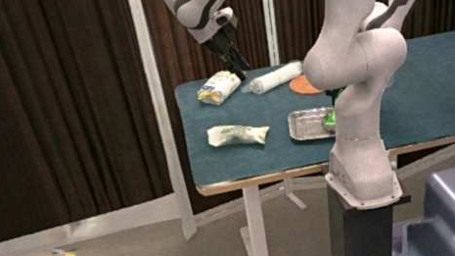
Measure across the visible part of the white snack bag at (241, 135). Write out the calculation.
True span ≈ 17.6 cm
Endpoints: (208, 135), (264, 135)
Span in pixels = 264 − 208 = 56 px
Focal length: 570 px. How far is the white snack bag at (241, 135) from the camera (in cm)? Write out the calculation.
Distance = focal length × true span ÷ span in pixels = 570 × 17.6 ÷ 56 = 179.1 cm
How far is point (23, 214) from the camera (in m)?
2.409
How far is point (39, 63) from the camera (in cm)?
205.0
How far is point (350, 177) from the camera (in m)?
1.412
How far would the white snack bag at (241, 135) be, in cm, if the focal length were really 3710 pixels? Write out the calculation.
Distance = focal length × true span ÷ span in pixels = 3710 × 17.6 ÷ 56 = 1166.0 cm
